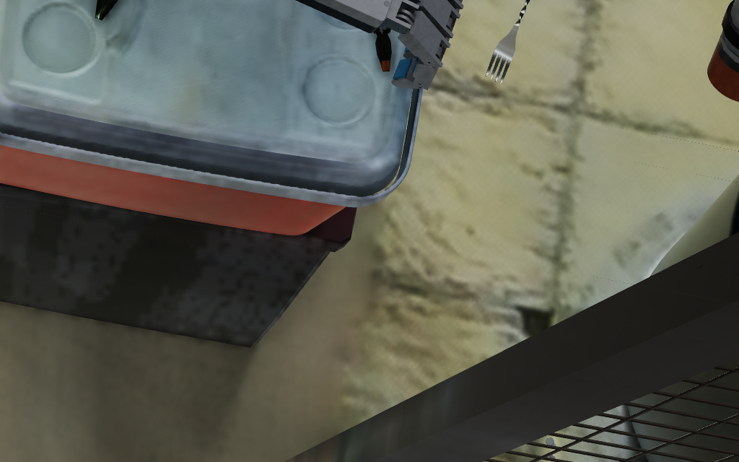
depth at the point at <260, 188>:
266 centimeters
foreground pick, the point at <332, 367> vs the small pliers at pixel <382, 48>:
the small pliers at pixel <382, 48>
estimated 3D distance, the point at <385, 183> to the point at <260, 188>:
13 centimeters
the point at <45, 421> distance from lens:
354 centimeters
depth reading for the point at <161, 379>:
358 centimeters
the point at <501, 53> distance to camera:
257 centimeters
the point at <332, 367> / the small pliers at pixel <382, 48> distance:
103 centimeters
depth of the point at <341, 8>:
251 centimeters
